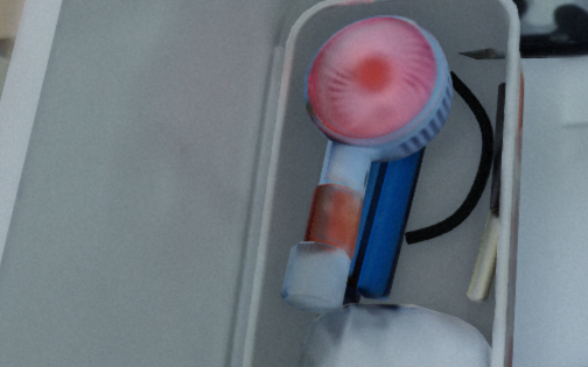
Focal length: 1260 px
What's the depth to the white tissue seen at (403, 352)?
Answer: approx. 545 mm
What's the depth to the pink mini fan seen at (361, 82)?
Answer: approx. 587 mm
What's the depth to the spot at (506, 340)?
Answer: approx. 544 mm
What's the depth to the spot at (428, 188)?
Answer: approx. 614 mm
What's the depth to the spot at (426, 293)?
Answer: approx. 592 mm
